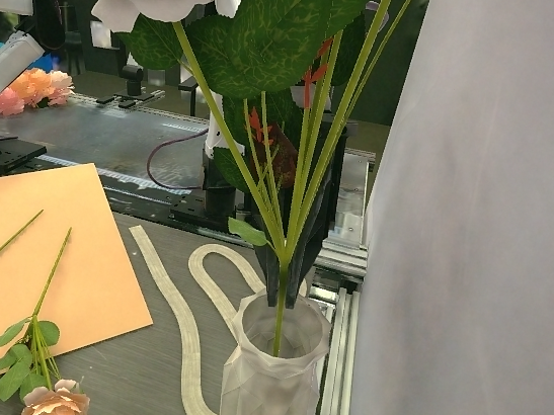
depth at point (46, 112) - 1.150 meters
more distant: point (491, 131) or point (523, 353) - Point (491, 131)
greater camera distance (point (485, 147), point (335, 255)) - Point (335, 255)
range point (157, 120) to point (523, 353) - 1.212 meters
point (157, 120) z-depth - 1.206 meters
straight-line distance point (491, 131) to point (105, 414) - 0.481 meters
